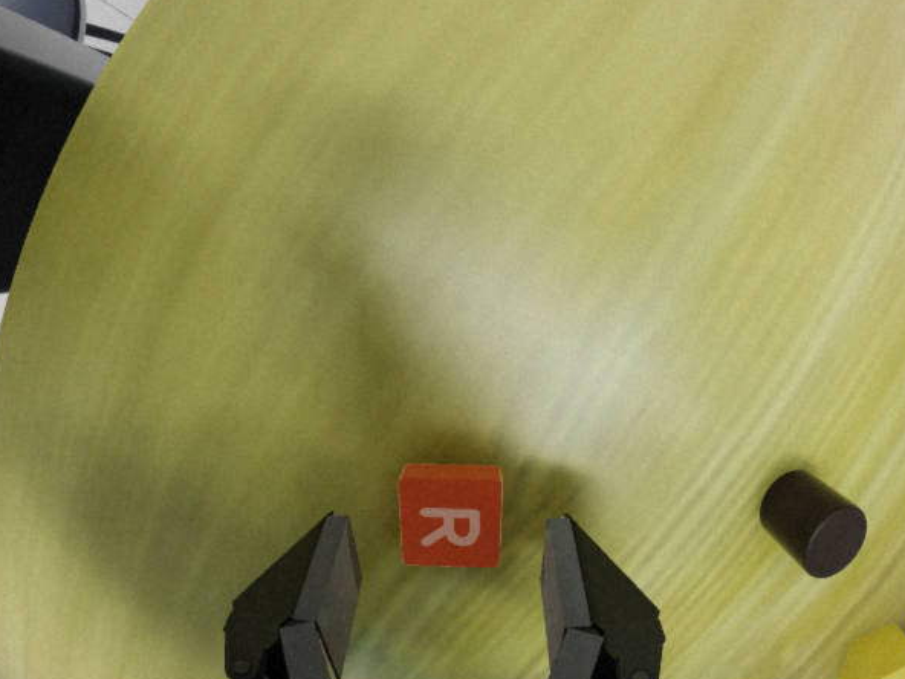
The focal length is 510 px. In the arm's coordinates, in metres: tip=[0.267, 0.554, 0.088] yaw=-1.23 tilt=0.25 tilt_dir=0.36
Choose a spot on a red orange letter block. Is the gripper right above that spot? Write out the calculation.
Red orange letter block: pixel (442, 536)
Going straight down, the gripper lands at: (450, 531)
Offset right in the image ≈ -0.003 m
Offset up in the image ≈ -0.001 m
Image right, in the arm's axes = (cos(yaw), sin(yaw)) = (cos(-1.23), sin(-1.23)) = (0.334, -0.942)
Image up, in the arm's axes = (-sin(yaw), cos(yaw)) = (0.942, 0.334)
Move = offset right · image right + offset up · image up = -0.003 · (0.334, -0.942) + (-0.001) · (0.942, 0.334) = (-0.002, 0.002) m
Target = tip + move = (0.267, 0.554) + (-0.002, 0.002) = (0.265, 0.556) m
Length of the move = √((-0.002)² + 0.002²) = 0.003 m
Lined up (within 0.02 m)? 0.003 < 0.02, so yes
